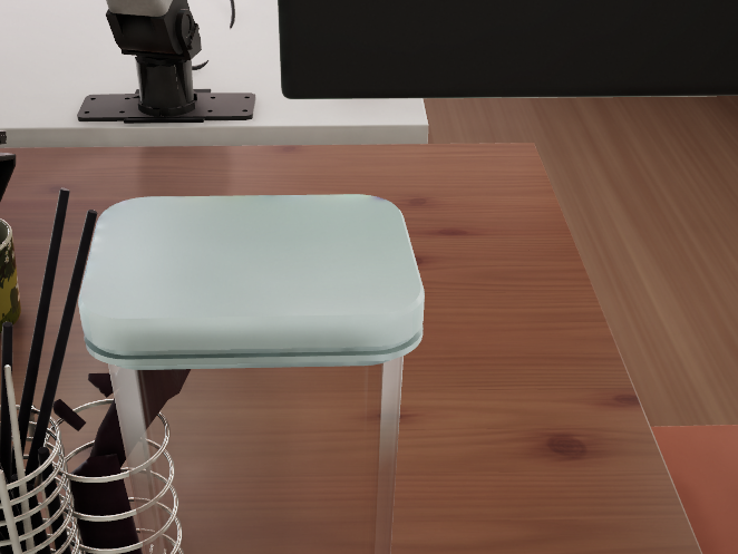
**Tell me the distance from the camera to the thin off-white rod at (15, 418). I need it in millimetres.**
About 490 mm

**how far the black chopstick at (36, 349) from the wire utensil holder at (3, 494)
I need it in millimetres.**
About 74 mm

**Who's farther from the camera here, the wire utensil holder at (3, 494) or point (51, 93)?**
Point (51, 93)

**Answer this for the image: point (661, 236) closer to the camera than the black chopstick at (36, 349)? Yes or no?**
No

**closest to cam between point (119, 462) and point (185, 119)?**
Point (119, 462)

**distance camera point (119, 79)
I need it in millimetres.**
About 1304 mm

